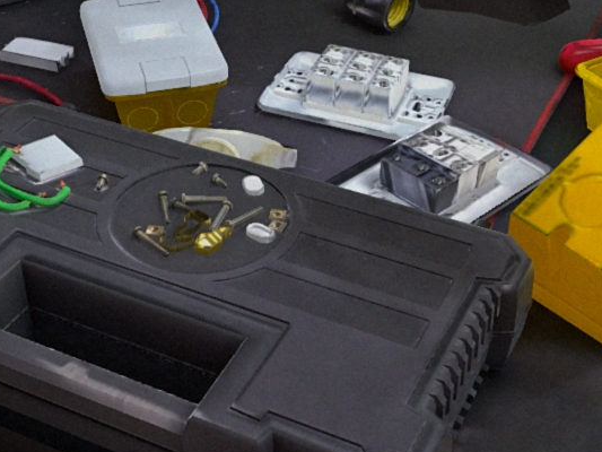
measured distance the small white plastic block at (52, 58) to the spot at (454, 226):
14.0 inches
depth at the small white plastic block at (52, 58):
29.9 inches
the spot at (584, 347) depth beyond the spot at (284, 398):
4.6 inches
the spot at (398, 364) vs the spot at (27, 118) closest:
the spot at (398, 364)
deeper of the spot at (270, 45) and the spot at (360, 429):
the spot at (270, 45)
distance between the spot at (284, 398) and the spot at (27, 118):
10.0 inches
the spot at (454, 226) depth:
21.0 inches
